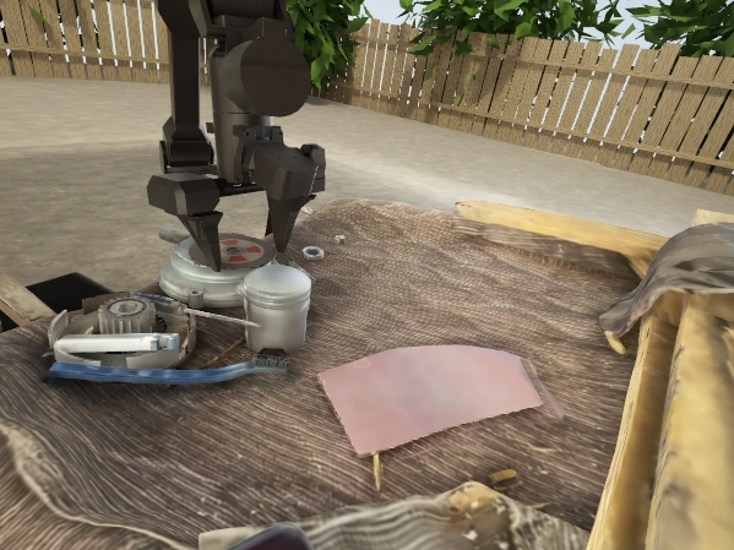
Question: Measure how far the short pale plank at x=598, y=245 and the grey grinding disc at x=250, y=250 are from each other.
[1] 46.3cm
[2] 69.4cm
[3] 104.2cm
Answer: 1

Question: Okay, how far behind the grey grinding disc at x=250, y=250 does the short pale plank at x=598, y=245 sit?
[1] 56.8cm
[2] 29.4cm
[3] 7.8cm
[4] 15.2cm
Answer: 3

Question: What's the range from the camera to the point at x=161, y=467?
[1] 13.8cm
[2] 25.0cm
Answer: 2

